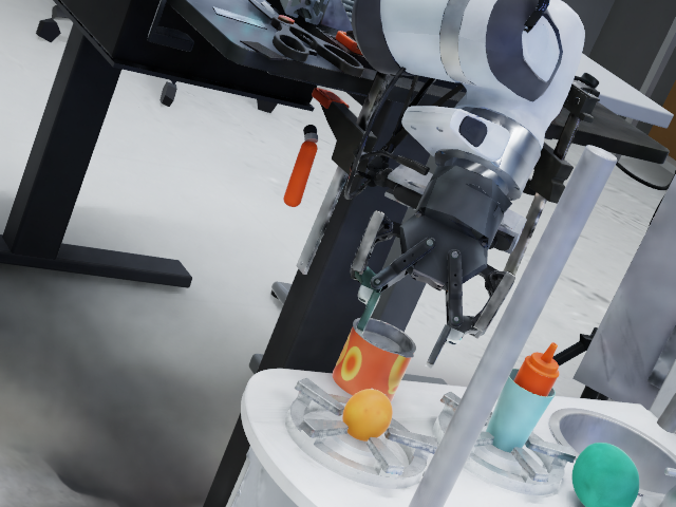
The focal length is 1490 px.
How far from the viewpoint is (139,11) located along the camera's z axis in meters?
1.829

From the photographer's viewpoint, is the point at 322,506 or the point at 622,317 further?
the point at 622,317

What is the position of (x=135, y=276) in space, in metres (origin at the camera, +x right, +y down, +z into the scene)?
(-0.348, 0.039, 2.559)

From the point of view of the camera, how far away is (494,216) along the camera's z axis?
1.325 metres

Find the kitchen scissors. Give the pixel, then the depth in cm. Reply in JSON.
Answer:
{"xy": [281, 39], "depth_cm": 146.6}

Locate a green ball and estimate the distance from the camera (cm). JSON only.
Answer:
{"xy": [594, 486], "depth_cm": 136.2}

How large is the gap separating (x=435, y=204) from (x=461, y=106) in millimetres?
99

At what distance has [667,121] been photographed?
7.686ft

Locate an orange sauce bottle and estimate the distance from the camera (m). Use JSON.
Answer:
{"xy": [523, 380], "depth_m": 1.373}

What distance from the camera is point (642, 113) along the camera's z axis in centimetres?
231.2

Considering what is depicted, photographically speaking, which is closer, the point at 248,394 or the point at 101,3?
the point at 248,394

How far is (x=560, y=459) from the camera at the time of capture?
1.415 metres

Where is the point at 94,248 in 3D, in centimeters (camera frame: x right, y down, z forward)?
(-42.1, -0.8, 256.9)

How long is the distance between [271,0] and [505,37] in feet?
1.439

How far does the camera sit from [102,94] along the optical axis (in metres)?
2.365

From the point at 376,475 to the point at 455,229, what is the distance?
0.231m

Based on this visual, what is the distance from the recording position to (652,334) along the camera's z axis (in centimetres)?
186.9

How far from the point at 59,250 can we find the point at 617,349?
3.398ft

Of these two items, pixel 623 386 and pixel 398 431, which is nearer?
pixel 398 431

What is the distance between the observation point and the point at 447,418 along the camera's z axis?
1417mm

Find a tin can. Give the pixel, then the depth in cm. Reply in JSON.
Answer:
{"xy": [369, 365], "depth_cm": 139.7}
